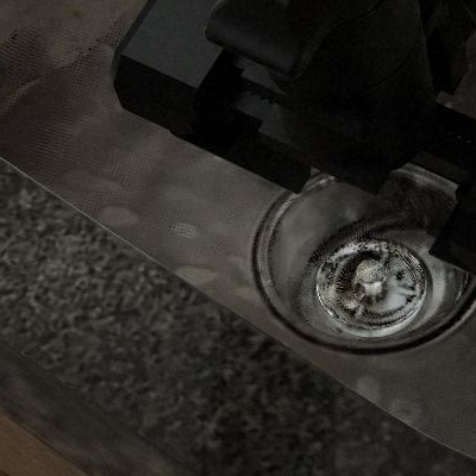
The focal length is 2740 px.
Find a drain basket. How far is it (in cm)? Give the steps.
Pixel: (358, 290)
Edge pixels: (315, 287), (426, 287)
Span in the image = 426 - 315 = 111 px
True span ≈ 4.5 cm
Distance from the camera = focal length · true span / span in the image = 2740 · 4.5 / 111 = 111.1 cm
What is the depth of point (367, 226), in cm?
112.4
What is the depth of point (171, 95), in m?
1.01
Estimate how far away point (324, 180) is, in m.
1.11
